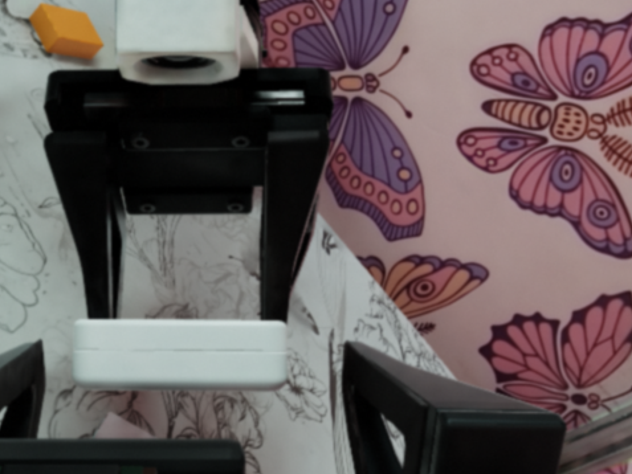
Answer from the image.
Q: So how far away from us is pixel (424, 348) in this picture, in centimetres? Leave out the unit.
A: 69.0
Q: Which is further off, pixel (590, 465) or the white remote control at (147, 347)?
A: pixel (590, 465)
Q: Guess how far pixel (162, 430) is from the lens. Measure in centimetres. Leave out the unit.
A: 39.3
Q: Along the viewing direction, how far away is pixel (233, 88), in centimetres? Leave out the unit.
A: 26.8
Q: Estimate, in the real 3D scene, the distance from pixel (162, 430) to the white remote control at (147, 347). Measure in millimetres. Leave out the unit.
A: 235
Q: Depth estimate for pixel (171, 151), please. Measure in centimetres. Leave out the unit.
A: 27.4
